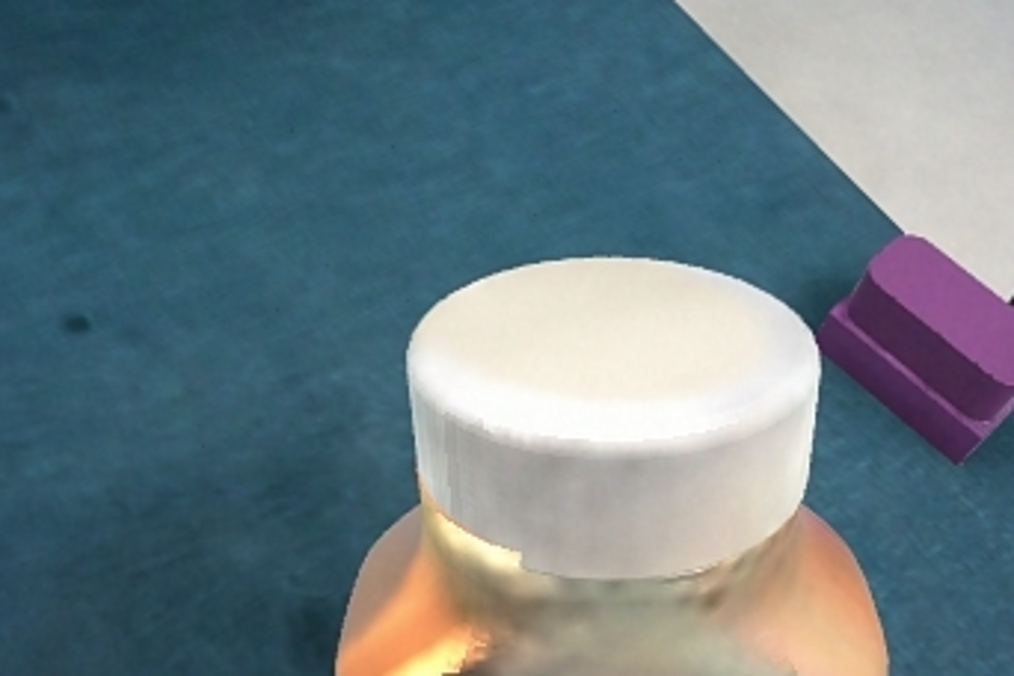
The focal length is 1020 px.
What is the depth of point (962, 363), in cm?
30.0
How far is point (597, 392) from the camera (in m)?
0.09
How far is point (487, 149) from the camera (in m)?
0.36
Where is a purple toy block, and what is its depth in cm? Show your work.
Location: (935, 366)
Edges: (859, 281), (1012, 408)
Size in the image = sqrt((1012 - 859)**2 + (408 - 281)**2) = 199 px
Physical size ~ 5.9 cm
Distance = focal length * physical size / size in the image = 1020 * 5.9 / 199 = 30.2 cm
